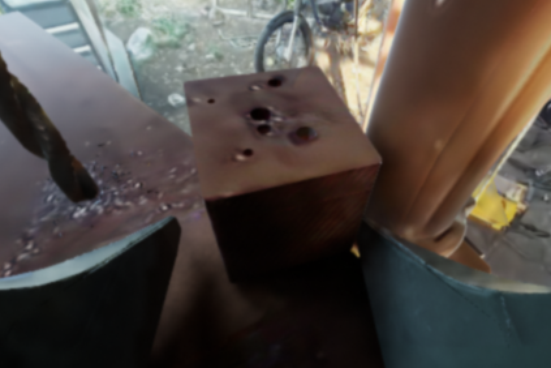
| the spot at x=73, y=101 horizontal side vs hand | left |
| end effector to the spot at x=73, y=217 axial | 1.2 cm |
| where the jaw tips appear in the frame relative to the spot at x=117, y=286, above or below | above |
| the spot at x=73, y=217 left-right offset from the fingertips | 10.6 cm to the left |
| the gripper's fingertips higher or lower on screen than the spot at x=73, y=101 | lower |
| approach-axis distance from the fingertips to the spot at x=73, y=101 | 11.7 cm |
